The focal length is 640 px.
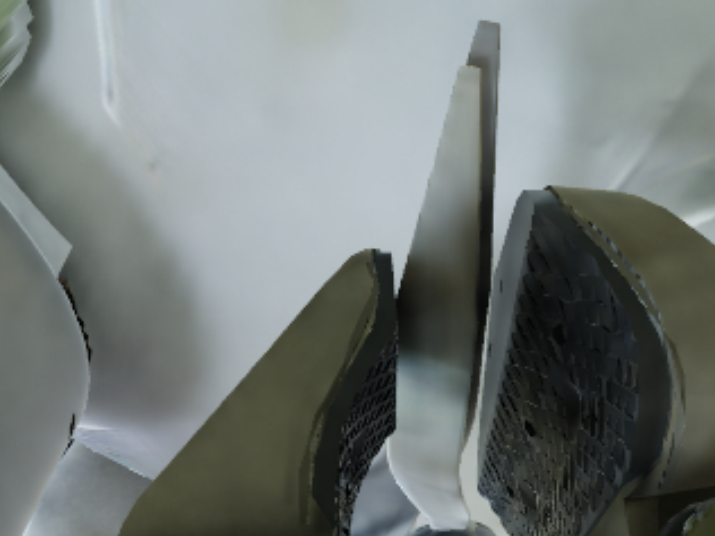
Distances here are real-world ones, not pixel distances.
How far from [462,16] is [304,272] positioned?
0.104 metres

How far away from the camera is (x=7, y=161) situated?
0.212 meters

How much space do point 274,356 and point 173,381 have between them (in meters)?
0.236

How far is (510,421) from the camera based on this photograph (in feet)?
0.249

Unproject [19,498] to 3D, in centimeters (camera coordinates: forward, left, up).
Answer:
(20.7, 12.5, -9.1)

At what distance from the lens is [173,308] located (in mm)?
245

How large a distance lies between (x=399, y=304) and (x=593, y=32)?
0.094 metres

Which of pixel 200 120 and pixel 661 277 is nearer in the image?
pixel 661 277

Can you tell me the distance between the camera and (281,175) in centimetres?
18.6

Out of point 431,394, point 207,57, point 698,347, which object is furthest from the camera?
point 207,57

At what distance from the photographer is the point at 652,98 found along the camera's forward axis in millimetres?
143

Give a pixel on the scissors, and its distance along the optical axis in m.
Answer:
(458, 229), 0.069 m

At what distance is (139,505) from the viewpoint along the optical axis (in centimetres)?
5.6

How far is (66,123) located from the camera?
0.192 m

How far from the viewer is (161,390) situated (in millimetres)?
294

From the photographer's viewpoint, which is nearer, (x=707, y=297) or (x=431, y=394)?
(x=707, y=297)

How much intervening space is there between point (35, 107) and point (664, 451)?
20.8cm

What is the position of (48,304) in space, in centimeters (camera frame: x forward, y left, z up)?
(21.9, 11.4, -1.7)
